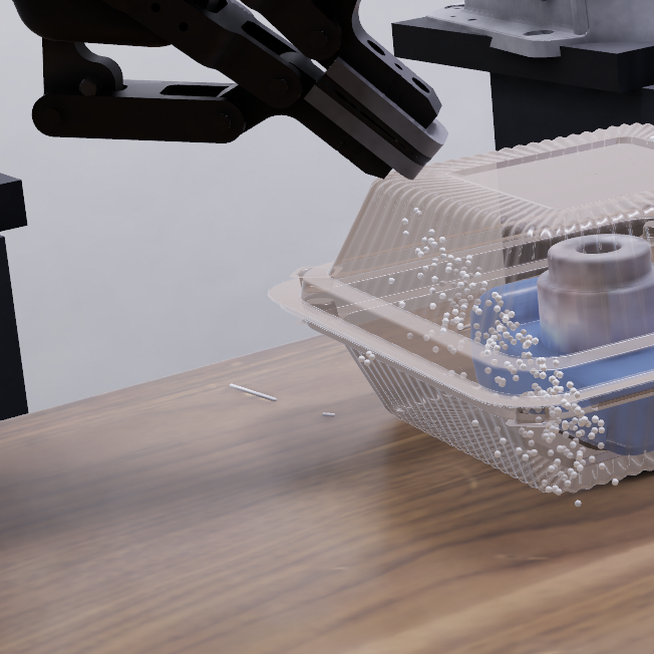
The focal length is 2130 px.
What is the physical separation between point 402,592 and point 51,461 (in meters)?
0.149

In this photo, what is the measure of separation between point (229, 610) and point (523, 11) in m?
0.720

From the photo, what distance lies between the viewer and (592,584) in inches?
19.55

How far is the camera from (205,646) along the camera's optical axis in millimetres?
485

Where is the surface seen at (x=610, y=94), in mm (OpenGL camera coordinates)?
(148, 121, -1106)

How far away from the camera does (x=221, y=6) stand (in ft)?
1.953

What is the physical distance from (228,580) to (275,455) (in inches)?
3.37

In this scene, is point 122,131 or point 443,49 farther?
point 443,49

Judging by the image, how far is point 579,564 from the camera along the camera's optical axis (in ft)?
1.667

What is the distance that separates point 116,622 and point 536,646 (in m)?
0.101

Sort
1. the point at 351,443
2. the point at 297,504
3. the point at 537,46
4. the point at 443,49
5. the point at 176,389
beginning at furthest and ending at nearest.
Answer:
the point at 443,49
the point at 537,46
the point at 176,389
the point at 351,443
the point at 297,504

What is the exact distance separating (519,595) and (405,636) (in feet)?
0.104

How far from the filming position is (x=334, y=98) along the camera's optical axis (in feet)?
1.891

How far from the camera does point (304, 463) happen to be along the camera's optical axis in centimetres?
59.2

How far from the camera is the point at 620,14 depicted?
43.30 inches

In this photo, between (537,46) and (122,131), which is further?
(537,46)

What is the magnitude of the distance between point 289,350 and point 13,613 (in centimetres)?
20.2

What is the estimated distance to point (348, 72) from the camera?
574 mm

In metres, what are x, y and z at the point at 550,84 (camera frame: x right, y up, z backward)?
(0.121, 0.131, -1.147)

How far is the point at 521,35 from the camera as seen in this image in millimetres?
1128

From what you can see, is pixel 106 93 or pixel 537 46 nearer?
pixel 106 93

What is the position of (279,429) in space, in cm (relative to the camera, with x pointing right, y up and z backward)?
(-1.4, -3.0, -62.2)

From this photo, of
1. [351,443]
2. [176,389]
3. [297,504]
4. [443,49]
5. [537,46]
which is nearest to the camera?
[297,504]
